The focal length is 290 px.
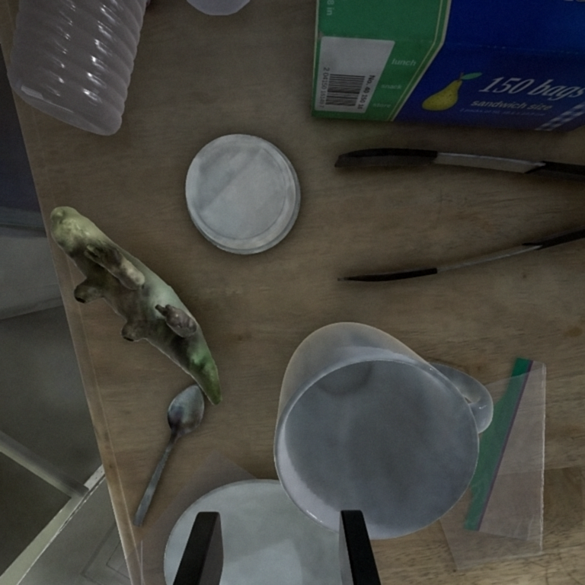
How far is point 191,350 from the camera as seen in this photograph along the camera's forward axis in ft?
0.641

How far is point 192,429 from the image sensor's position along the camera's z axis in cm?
24.6

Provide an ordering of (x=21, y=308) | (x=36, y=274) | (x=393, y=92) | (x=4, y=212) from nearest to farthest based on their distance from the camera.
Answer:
(x=393, y=92)
(x=4, y=212)
(x=36, y=274)
(x=21, y=308)

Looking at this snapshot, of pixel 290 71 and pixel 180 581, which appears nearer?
pixel 180 581

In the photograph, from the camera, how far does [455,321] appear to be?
0.776 ft

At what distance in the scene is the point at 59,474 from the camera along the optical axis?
342mm

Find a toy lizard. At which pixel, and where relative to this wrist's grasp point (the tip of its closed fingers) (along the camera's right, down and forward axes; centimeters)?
(119, 273), offset (-10.1, -9.3, 7.7)

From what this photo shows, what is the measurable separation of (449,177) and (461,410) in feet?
0.575

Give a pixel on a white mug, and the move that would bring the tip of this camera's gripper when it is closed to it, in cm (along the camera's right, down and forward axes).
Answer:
(401, 449), offset (7.1, 1.7, 8.1)

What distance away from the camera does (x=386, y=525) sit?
0.141 metres

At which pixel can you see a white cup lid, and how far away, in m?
(255, 196), 0.203 m

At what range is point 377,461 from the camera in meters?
0.180

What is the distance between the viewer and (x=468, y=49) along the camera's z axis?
0.140 meters

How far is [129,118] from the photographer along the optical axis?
21.8cm

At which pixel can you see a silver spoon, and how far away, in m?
[187,406], 0.247 m

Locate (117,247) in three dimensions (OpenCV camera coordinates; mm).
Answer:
(-119, -31, 194)

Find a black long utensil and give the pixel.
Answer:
[359, 159]

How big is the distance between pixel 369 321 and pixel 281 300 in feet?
0.248

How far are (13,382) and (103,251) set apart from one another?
1.320 ft

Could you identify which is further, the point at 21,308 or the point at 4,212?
the point at 21,308

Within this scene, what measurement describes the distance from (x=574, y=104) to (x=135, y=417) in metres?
0.395

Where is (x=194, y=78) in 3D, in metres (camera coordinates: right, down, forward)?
(-0.073, -0.160, 0.214)
